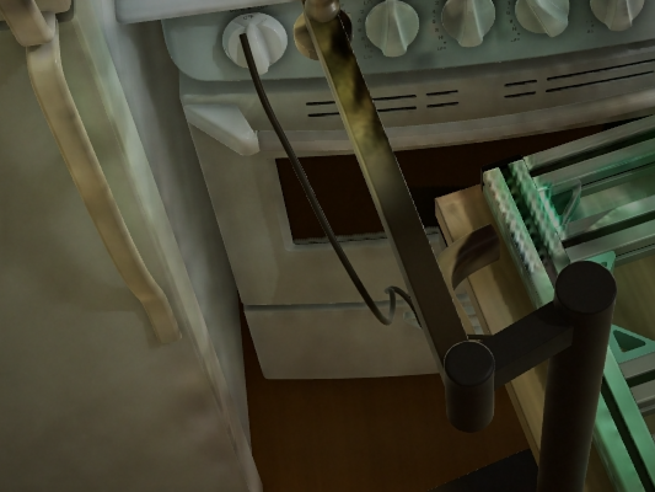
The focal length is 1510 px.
The distance from the camera to the surface at 400,456 is 7 feet.
The direct distance between the surface at 231,274 and the surface at 63,322 works out to 2 feet.
The range from the camera to the knob near 392,35 is 5 feet.
